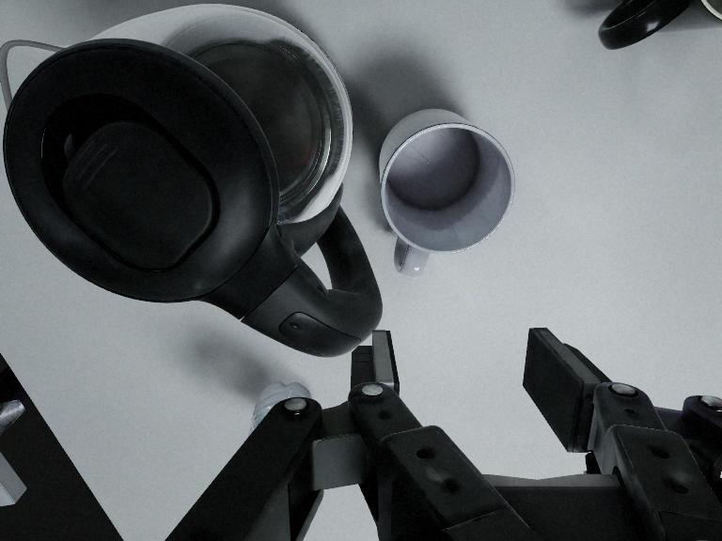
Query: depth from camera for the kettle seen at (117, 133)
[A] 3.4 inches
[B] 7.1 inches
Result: [B] 7.1 inches
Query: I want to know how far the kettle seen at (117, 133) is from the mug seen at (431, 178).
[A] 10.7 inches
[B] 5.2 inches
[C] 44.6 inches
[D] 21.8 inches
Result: [A] 10.7 inches
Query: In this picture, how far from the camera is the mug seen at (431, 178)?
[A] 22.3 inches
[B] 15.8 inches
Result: [B] 15.8 inches
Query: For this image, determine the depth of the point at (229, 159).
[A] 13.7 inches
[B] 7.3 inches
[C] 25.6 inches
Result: [B] 7.3 inches
